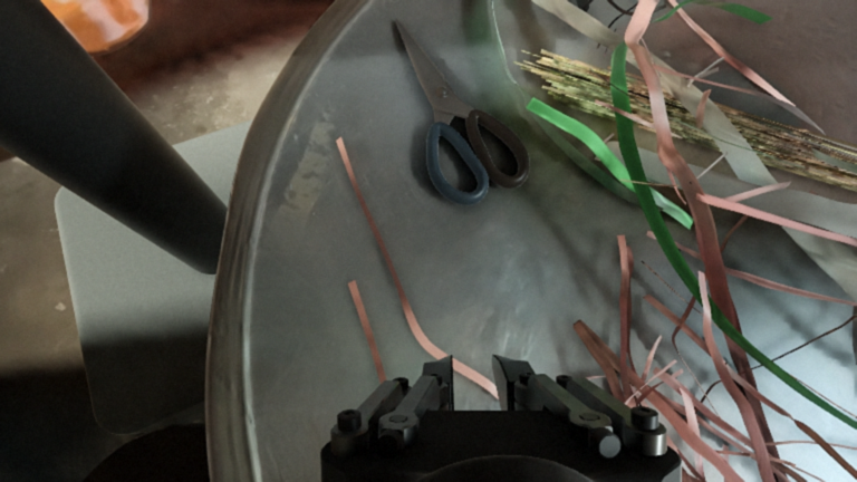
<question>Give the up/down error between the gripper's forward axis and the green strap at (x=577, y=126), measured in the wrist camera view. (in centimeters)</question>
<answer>15.4 up</answer>
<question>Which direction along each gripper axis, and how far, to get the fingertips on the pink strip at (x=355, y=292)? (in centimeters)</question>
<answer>8.1 to the left, then 2.3 up, then 8.3 forward</answer>
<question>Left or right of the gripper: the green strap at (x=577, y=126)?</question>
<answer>right</answer>
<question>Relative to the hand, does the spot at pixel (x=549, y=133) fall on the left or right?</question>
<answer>right</answer>
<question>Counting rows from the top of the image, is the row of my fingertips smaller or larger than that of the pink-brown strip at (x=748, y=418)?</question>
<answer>smaller</answer>
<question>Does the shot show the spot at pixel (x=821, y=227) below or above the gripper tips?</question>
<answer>above</answer>
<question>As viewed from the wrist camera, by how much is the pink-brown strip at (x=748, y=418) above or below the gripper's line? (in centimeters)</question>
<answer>5.1 down</answer>
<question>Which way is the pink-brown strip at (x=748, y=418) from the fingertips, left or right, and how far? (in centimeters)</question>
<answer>18.0 to the right</answer>
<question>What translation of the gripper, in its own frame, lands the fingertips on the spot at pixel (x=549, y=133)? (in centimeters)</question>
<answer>7.4 to the right, then 15.3 up, then 14.4 forward</answer>
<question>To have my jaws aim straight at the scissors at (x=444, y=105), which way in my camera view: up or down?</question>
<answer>up</answer>
